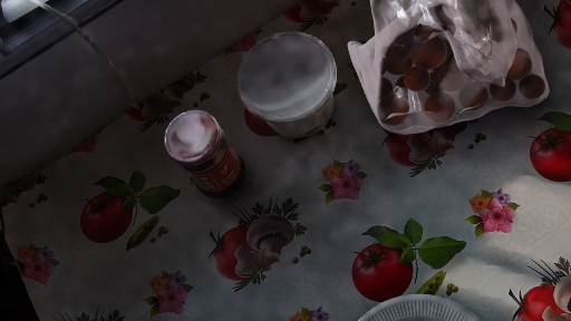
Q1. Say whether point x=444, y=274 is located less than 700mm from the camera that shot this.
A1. No

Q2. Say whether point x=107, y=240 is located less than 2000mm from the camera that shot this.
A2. Yes

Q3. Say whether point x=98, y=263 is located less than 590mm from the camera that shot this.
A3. No

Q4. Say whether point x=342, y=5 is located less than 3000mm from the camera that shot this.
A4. Yes

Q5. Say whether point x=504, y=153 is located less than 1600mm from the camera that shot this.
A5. Yes

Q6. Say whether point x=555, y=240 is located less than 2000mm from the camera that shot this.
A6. Yes

